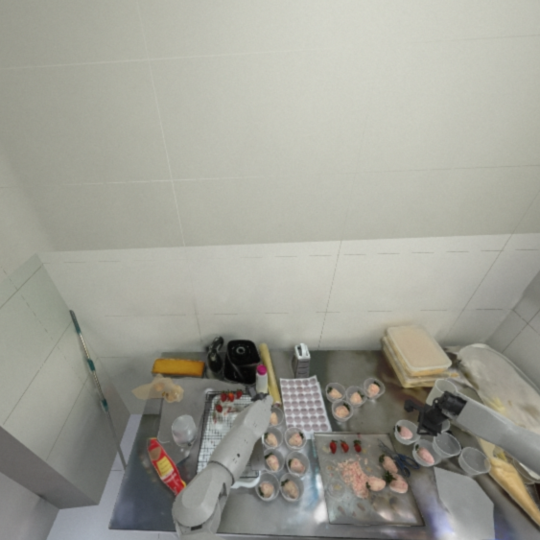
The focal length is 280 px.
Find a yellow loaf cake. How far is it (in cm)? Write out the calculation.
Location: (160, 367)
Endpoints: (152, 367), (205, 370)
Apparent size = sqrt((205 - 152)**2 + (370 - 367)**2) = 53 px
Physical size ~ 30.5 cm
Depth = focal length * physical size / apparent size = 280 * 30.5 / 53 = 161.1 cm
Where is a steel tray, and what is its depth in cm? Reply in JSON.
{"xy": [387, 503], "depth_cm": 108.9}
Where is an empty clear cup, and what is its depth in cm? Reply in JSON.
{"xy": [453, 449], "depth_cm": 121.4}
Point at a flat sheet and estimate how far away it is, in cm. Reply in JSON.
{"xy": [465, 489], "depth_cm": 110.4}
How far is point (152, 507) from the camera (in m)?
1.121
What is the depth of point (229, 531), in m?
1.050
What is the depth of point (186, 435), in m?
1.247
